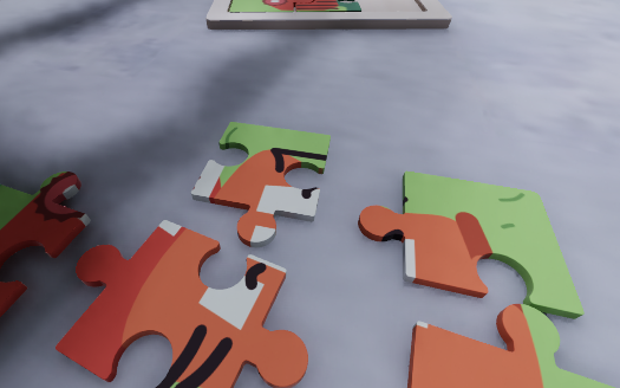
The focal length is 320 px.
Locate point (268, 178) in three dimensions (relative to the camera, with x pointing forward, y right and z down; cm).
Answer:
(7.7, -1.1, -0.4)

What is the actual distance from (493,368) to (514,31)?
0.150 metres

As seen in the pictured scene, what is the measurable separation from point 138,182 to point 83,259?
0.96 inches

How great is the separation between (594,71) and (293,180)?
122 millimetres

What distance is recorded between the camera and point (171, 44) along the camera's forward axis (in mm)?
130

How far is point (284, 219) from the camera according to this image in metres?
0.072

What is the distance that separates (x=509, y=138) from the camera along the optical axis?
0.099 meters

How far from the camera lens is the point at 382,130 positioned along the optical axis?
0.320ft

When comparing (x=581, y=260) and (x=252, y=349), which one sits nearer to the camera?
(x=252, y=349)

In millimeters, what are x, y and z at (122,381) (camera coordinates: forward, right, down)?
(47, -31, 30)

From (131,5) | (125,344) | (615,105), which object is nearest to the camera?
(125,344)

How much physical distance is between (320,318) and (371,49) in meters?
0.113

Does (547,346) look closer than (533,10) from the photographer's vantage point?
Yes

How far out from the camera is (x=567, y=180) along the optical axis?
3.49 inches

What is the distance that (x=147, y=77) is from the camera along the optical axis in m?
0.110

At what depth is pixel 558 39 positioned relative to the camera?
0.485 ft

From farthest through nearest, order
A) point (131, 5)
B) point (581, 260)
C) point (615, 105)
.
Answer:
point (131, 5)
point (615, 105)
point (581, 260)

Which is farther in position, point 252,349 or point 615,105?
point 615,105

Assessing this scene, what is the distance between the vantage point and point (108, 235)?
2.55 inches

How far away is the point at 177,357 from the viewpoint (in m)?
0.048

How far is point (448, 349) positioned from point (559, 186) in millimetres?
57

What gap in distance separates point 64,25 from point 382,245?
17.5 centimetres

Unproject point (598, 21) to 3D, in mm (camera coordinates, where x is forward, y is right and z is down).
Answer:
(163, 125, -76)
